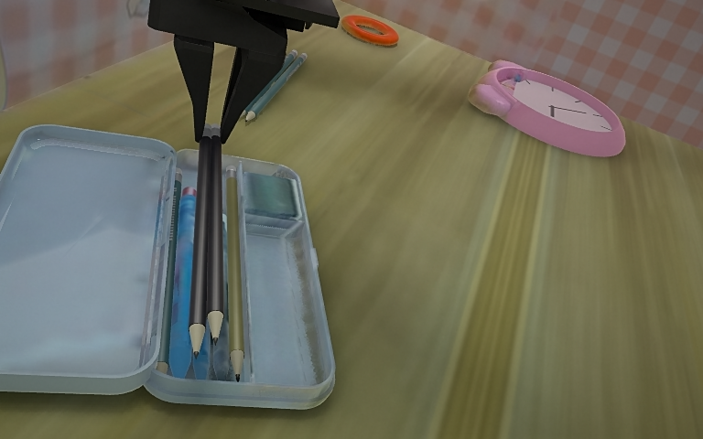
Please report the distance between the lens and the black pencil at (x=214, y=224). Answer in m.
approximately 0.32 m
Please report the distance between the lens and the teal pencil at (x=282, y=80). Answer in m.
approximately 0.61 m
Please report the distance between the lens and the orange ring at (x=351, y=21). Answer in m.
approximately 0.81 m
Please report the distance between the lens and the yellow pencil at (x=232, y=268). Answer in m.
approximately 0.36 m
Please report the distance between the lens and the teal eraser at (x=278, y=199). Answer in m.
approximately 0.43 m
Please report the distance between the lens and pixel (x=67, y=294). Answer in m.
approximately 0.32 m
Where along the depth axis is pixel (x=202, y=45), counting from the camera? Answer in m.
approximately 0.33 m
